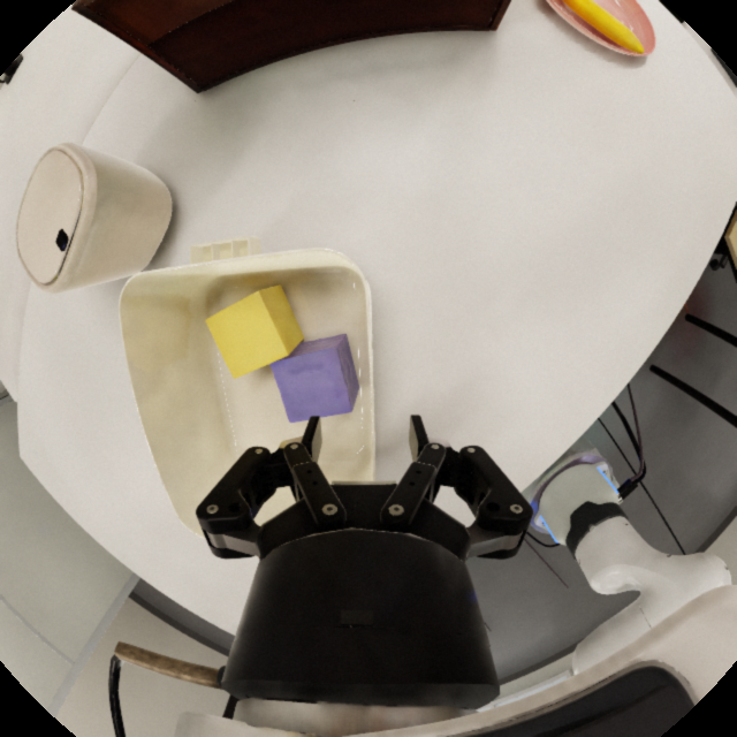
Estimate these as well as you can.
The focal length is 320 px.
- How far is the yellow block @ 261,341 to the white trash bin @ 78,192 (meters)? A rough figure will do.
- 0.21 m.
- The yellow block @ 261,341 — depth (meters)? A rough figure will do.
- 0.26 m.
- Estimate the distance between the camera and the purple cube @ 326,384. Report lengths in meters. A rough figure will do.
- 0.27 m.
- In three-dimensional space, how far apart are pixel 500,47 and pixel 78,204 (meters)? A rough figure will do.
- 0.44 m.
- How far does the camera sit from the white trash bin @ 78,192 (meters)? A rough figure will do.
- 0.16 m.
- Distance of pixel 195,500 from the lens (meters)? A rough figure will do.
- 0.28 m.
